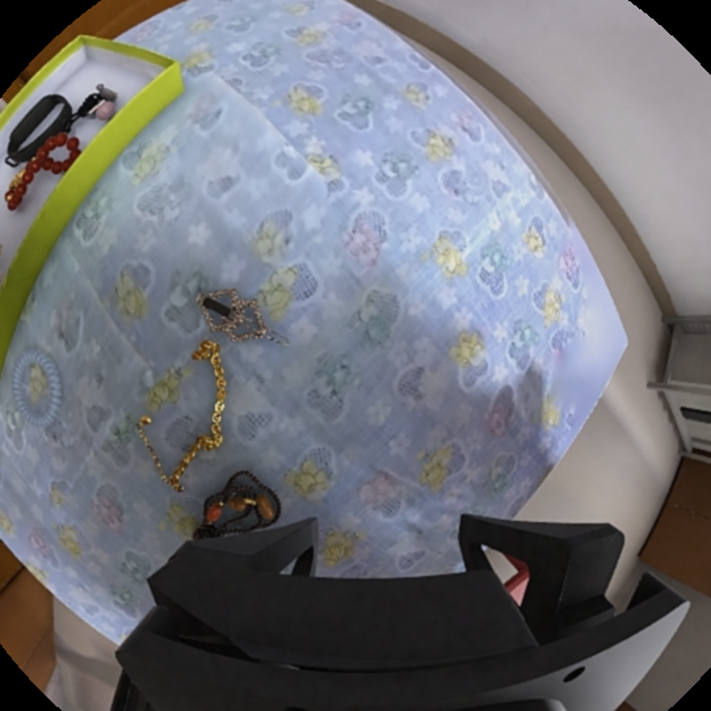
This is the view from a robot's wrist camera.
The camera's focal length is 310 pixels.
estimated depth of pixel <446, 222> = 20.3 cm
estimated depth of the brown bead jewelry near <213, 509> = 16.0 cm
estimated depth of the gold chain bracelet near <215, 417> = 16.9 cm
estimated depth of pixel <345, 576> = 19.3 cm
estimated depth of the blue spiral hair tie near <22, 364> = 12.6 cm
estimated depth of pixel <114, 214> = 14.9 cm
